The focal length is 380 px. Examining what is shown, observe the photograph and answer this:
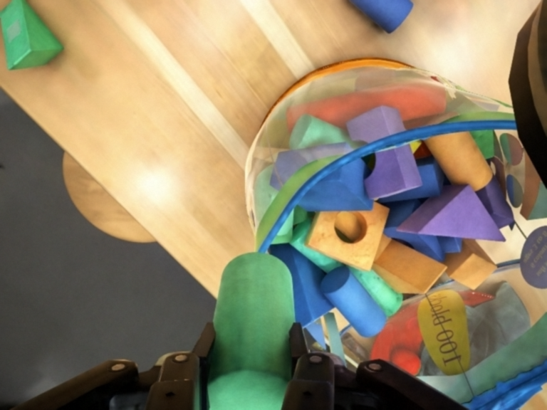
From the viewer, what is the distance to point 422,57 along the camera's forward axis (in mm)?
469

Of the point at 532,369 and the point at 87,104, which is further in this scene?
the point at 87,104

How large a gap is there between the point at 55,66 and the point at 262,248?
0.411 m

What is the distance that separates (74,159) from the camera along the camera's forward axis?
52.6 cm

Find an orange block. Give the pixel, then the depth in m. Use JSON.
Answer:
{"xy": [369, 245], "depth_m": 0.403}

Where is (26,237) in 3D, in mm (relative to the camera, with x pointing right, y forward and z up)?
(-1141, 1738, -150)

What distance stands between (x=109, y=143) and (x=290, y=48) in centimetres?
27.4

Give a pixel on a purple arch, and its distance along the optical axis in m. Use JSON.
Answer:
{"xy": [395, 164], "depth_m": 0.324}

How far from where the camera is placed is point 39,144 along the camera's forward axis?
1.573 meters

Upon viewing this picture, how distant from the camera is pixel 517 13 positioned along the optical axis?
448 millimetres

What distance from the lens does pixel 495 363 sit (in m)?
0.347

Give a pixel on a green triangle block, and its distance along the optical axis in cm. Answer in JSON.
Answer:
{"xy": [31, 48], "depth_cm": 40.7}

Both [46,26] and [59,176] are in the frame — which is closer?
[46,26]

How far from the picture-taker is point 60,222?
5.599ft

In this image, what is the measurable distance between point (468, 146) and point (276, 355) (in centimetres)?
30.5

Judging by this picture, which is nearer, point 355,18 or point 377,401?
point 377,401

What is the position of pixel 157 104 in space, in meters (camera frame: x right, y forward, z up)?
(-0.153, 0.495, 0.133)

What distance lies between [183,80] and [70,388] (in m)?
0.437

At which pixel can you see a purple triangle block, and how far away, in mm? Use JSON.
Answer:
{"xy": [439, 213], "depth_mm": 358}

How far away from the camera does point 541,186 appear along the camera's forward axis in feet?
1.181

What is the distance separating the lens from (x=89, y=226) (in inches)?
67.42
